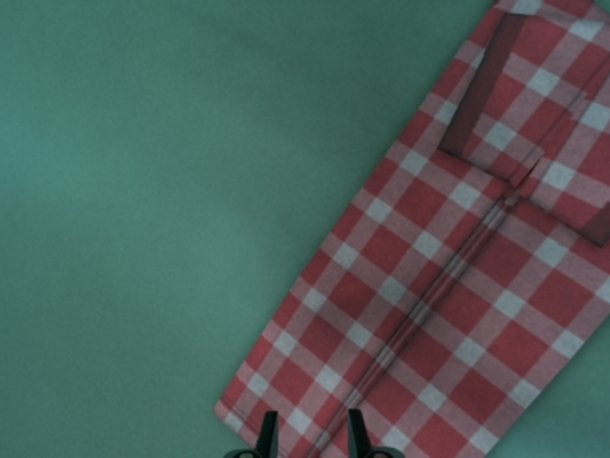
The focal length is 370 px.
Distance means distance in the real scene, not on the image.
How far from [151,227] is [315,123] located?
0.560 feet

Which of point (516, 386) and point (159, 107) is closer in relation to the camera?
point (516, 386)

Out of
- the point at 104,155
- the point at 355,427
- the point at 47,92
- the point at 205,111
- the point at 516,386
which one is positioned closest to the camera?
the point at 355,427

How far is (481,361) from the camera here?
233mm

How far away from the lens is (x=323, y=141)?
0.281 m

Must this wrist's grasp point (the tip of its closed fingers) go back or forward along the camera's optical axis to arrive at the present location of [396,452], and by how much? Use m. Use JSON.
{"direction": "back", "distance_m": 0.034}

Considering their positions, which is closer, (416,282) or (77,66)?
(416,282)

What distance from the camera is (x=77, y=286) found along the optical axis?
352 mm

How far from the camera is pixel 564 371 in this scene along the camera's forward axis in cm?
22.7

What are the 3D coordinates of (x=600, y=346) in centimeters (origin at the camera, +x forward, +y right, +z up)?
(22.2, 18.1, -7.2)

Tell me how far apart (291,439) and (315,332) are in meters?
0.081

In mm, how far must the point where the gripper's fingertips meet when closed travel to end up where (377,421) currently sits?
94

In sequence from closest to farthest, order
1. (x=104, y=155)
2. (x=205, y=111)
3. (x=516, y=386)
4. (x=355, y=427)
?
(x=355, y=427), (x=516, y=386), (x=205, y=111), (x=104, y=155)

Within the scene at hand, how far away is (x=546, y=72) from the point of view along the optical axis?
0.224 m

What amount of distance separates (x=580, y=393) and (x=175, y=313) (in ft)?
0.977

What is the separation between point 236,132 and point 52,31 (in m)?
0.241

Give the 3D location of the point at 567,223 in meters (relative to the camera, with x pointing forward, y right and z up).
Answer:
(0.218, 0.158, 0.003)

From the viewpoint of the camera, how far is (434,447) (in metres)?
0.240

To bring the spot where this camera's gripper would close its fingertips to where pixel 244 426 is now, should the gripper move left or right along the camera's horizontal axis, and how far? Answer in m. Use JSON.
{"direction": "left", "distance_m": 0.050}

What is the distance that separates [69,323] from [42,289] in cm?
4.7

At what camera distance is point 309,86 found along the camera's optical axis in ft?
0.940

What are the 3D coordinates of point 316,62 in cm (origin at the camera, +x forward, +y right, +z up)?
(28.5, 0.9, 13.0)

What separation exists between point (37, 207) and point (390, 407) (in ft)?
1.235

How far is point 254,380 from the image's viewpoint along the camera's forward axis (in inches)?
11.10

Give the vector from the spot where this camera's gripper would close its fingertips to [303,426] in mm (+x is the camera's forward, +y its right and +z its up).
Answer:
(90, -5, -48)

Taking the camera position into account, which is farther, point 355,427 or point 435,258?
point 435,258

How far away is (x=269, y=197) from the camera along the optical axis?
29.4 cm
